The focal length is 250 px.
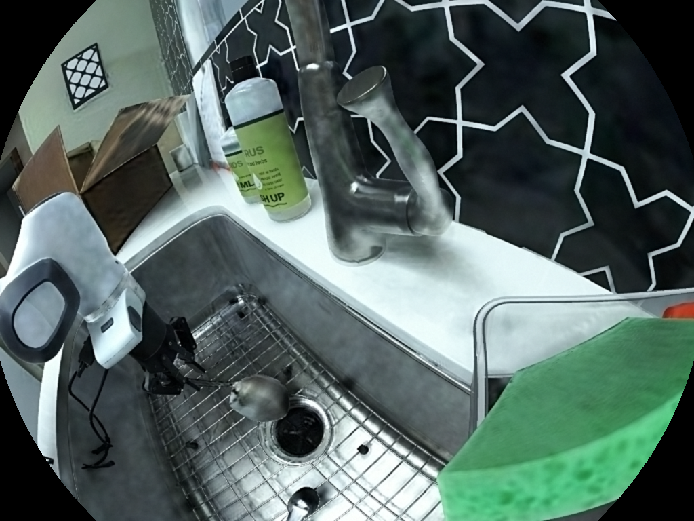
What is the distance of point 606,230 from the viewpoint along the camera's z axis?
4.61 inches

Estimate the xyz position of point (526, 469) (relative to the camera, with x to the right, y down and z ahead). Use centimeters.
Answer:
(3.1, 3.6, 2.4)

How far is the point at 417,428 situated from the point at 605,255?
27.9cm

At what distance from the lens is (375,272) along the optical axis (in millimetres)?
212

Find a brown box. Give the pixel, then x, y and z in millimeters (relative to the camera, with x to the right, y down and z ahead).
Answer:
[127, 144], at (-513, -269, 373)

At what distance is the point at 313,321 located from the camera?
0.314 meters

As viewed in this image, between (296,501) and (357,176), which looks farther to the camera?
(296,501)

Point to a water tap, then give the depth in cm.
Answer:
[341,184], 17.7 cm

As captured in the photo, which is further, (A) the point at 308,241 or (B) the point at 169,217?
(B) the point at 169,217

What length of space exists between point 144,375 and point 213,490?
0.316 meters

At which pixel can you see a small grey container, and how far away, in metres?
(185, 159), 0.837 metres

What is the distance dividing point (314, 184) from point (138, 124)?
456 mm

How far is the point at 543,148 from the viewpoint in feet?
0.433

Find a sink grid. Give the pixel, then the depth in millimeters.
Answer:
(194, 445), 291 millimeters

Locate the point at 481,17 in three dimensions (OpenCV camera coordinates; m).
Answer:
(0.096, -0.172, 0.097)

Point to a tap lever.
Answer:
[371,83]

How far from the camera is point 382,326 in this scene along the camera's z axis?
0.624ft

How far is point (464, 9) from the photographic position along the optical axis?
100 mm

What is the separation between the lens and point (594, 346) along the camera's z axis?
6.6 cm

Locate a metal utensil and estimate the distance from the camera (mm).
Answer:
(255, 393), 353 mm

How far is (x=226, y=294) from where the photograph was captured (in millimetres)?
531

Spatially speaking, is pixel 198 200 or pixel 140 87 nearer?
pixel 198 200

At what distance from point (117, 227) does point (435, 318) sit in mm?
659
